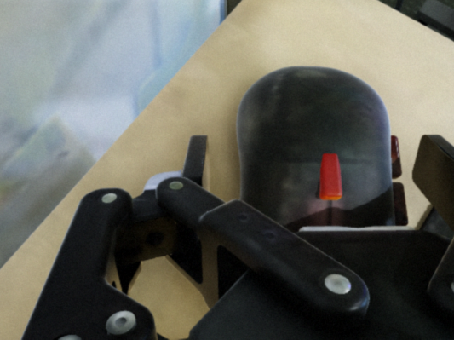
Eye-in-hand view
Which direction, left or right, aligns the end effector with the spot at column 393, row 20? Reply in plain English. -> Confirmed: right.
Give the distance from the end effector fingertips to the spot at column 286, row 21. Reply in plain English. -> About 7.6cm.
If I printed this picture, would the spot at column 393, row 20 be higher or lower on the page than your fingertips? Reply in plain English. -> In the picture, the spot at column 393, row 20 appears higher than the fingertips.
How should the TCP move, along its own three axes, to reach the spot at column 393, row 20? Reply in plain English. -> Move 5.4cm to the right, 4.2cm up and 6.5cm forward.
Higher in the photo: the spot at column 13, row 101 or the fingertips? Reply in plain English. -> The spot at column 13, row 101 is higher in the photo.
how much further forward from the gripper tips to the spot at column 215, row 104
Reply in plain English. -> Still 2.4cm.
